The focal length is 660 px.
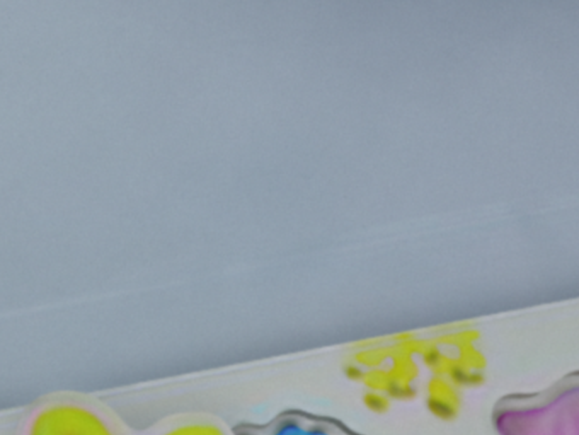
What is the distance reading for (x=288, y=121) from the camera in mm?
195

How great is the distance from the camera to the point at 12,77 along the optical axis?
0.188m

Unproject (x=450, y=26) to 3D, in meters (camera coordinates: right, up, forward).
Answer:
(0.048, 0.059, 0.227)

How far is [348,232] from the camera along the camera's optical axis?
0.584 ft

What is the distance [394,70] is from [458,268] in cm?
6.8

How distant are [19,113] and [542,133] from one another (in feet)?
0.489

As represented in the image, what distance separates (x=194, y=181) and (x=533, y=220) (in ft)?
0.293

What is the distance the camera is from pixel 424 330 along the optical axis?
159mm

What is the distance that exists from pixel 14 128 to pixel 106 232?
1.74 inches

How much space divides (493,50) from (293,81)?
64 mm

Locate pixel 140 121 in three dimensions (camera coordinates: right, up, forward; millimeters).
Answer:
(-43, 27, 187)

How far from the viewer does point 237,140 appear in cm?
18.9

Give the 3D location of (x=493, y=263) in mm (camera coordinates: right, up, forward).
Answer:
(50, -12, 180)

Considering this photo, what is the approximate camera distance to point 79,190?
171 millimetres

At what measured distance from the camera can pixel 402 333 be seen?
0.158m

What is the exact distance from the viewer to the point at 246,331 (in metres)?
0.157

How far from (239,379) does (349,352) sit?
0.086 ft

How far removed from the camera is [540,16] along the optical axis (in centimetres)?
23.6
